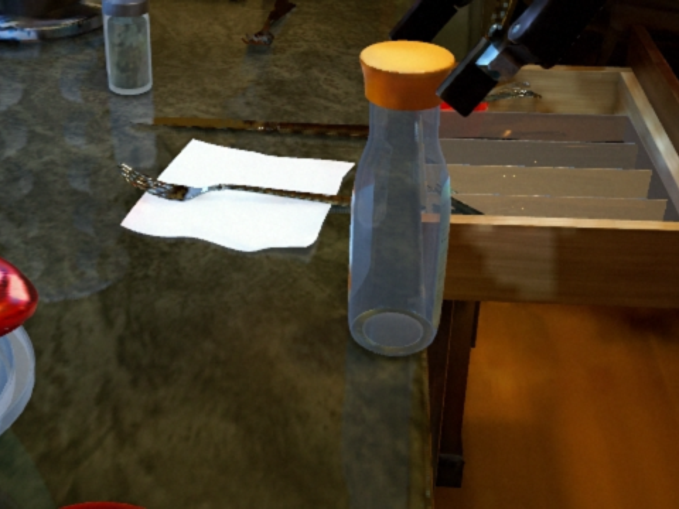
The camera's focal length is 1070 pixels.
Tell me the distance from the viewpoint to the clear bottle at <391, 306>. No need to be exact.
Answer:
Roughly 64 centimetres.
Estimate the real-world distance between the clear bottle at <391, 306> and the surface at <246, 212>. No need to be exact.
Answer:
Roughly 22 centimetres.
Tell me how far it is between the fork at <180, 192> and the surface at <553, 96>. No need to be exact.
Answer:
Roughly 70 centimetres.
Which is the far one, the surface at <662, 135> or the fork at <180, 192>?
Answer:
The surface at <662, 135>.
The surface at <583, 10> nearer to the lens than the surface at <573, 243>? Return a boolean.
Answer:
True
